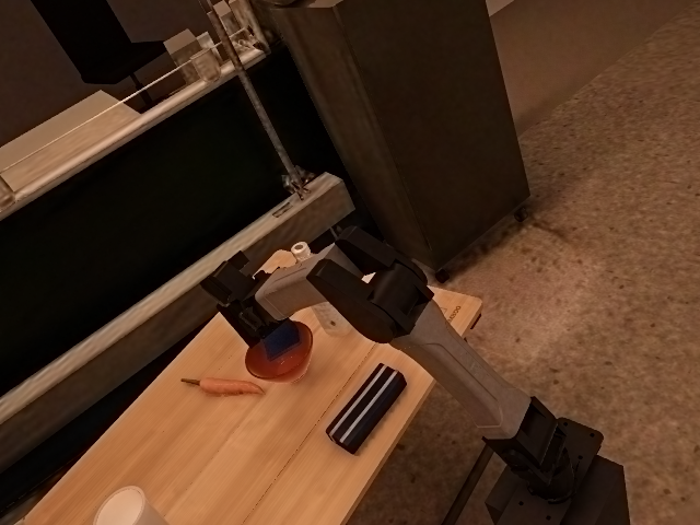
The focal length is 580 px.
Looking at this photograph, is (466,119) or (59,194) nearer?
(59,194)

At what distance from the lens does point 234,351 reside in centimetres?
127.3

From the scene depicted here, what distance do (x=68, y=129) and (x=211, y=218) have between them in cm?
66.5

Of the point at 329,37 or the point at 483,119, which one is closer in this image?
the point at 329,37

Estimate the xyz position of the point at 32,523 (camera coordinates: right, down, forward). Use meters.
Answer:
(-0.604, 0.496, 1.109)

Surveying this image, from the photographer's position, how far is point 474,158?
5.807ft

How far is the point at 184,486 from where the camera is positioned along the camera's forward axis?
104.8cm

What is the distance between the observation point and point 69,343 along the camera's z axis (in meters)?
1.641

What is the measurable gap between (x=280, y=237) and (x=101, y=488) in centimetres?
81.0

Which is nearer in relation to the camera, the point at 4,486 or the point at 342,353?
the point at 342,353

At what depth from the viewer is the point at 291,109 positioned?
175.5cm

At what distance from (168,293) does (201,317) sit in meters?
0.113

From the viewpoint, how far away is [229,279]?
36.07 inches

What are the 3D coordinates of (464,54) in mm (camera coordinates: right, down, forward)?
(314, -572, 1603)

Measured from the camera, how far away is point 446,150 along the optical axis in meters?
1.699

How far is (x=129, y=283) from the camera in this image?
1674 mm

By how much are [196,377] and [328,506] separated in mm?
468
